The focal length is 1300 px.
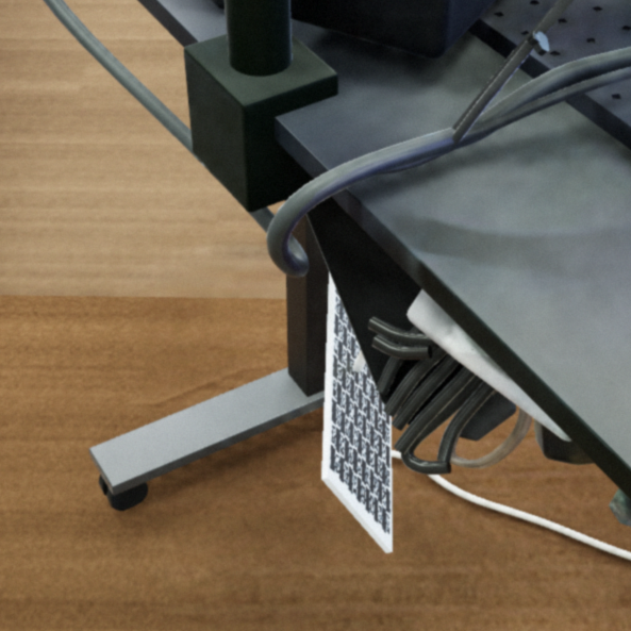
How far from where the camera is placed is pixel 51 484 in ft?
5.151

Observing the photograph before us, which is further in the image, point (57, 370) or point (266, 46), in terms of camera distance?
point (57, 370)

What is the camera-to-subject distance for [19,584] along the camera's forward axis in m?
1.461

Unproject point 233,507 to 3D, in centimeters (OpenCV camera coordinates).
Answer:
(-9.8, 22.8, 154.4)

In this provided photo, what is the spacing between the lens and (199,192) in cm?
200.6

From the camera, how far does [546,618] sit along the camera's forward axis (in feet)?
4.684

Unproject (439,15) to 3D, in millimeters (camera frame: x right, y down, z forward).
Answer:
(64, -155, 671)

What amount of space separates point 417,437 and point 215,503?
0.832 m

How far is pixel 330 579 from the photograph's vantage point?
1467mm

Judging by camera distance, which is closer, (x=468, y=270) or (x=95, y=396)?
(x=468, y=270)

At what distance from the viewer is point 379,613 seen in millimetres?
1433

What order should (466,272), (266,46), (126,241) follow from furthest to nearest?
1. (126,241)
2. (266,46)
3. (466,272)

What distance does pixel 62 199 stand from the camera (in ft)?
6.535

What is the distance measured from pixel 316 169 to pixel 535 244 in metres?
0.125

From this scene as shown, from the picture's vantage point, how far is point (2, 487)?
1566 millimetres

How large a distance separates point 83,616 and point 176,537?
0.144 m

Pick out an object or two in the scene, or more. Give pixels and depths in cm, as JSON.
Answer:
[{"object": "white cable", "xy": [612, 548], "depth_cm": 148.9}]

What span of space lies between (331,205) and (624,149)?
0.208 metres
